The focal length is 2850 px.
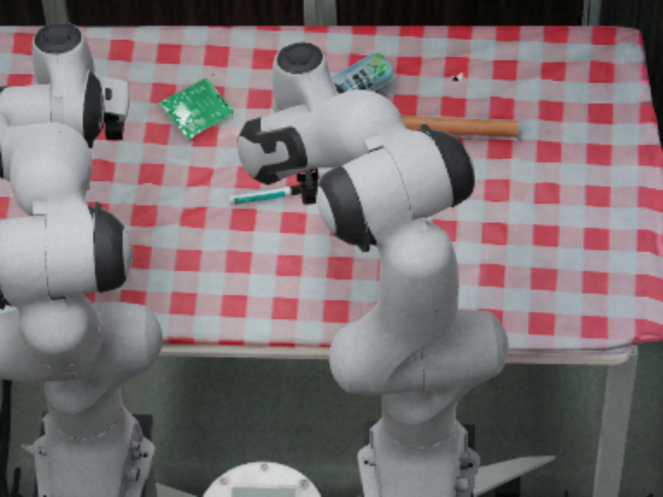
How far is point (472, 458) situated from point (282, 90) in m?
0.640

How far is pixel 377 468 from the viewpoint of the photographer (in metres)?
4.311

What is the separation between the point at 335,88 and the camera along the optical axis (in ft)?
13.865

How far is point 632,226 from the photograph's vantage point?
15.083 feet

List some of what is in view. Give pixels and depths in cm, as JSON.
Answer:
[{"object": "white marker", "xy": [259, 195], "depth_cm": 462.6}, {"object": "green flat packet", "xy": [199, 116], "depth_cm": 471.8}]

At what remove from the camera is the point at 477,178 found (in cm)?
465.2

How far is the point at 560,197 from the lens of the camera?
15.188ft

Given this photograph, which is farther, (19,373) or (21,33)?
(21,33)

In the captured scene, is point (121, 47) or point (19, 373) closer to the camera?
point (19, 373)

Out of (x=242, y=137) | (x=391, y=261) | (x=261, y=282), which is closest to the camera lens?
(x=391, y=261)

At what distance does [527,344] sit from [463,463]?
0.267 meters

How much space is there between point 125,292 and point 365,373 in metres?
0.651

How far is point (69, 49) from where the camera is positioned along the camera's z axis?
4.109m

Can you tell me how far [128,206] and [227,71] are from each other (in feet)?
1.019

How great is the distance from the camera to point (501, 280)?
4.547 meters

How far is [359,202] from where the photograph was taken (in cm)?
379.9

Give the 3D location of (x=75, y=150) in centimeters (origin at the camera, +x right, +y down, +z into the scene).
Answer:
(-34.6, -13.2, 384.7)

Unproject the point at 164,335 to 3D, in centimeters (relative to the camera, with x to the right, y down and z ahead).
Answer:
(-26.4, 13.8, 451.2)
